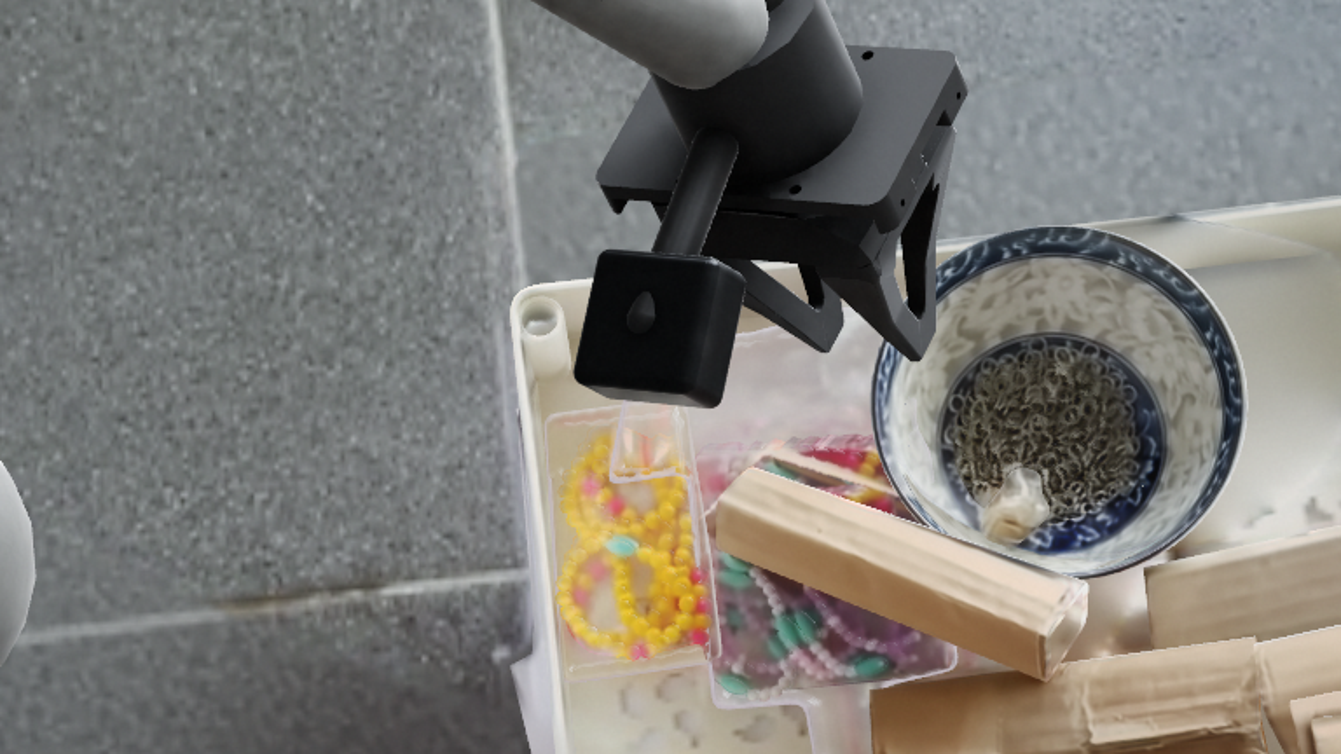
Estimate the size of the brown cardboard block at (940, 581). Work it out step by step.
Actual span ≈ 12.0 cm
Edges: (721, 494), (1077, 636)
Apparent span = √((1077 − 721)² + (636 − 494)²) = 383 px
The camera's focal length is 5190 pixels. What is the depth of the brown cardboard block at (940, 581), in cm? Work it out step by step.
Depth = focal length × actual span ÷ apparent span = 5190 × 12.0 ÷ 383 = 162.6 cm
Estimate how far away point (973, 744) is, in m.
1.621
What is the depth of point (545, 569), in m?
1.647
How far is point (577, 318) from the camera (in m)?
1.698
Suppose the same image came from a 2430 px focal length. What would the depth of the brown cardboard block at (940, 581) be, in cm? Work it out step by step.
Depth = focal length × actual span ÷ apparent span = 2430 × 12.0 ÷ 383 = 76.1 cm
